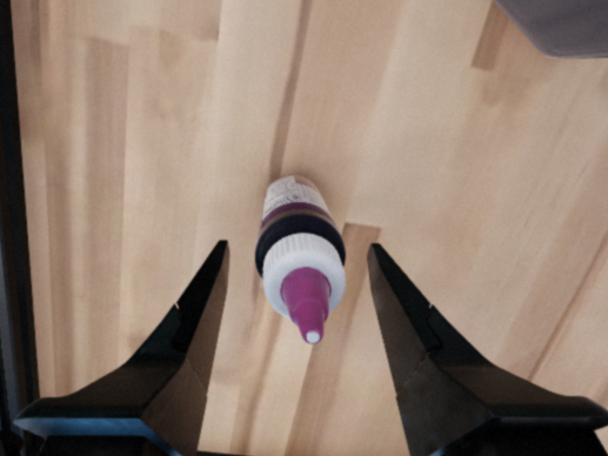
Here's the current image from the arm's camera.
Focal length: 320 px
The 3D distance between the surface at (184, 84) and the surface at (475, 451) comes to 18.7 cm.
Weighing the surface at (184, 84) against the surface at (206, 420) for camera distance, the nearer is the surface at (184, 84).
Relative to the camera, the surface at (29, 73) sits at a depth of 15.5 cm.
Looking through the camera, the surface at (292, 5) is about 15.6 cm away.
Of the two, the surface at (475, 451) and the surface at (72, 134), the one nearest the camera is the surface at (475, 451).
